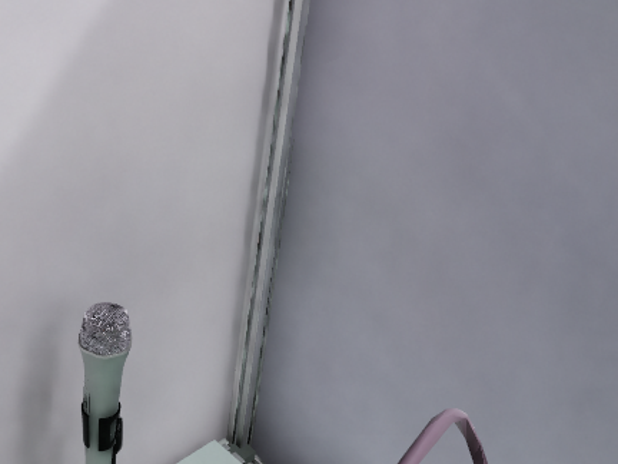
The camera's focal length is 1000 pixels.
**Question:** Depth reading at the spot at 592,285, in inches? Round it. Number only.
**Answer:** 35

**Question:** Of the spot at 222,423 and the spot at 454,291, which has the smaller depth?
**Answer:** spot at 454,291

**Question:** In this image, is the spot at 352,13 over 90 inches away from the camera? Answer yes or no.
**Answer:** No.

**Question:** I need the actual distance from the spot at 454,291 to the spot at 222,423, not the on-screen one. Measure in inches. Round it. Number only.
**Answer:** 19

